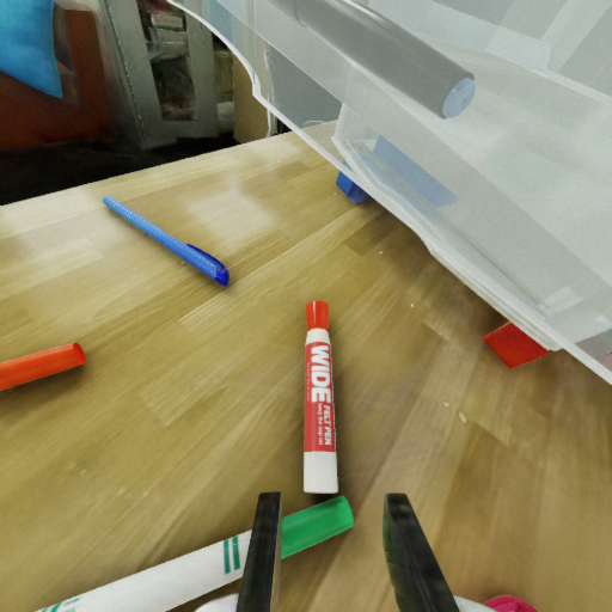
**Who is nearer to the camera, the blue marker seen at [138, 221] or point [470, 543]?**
Point [470, 543].

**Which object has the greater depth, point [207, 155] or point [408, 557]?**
Point [207, 155].

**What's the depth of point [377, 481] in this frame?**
14.5cm.

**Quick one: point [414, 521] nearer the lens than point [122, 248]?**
Yep.

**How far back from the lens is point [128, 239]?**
20.4cm.

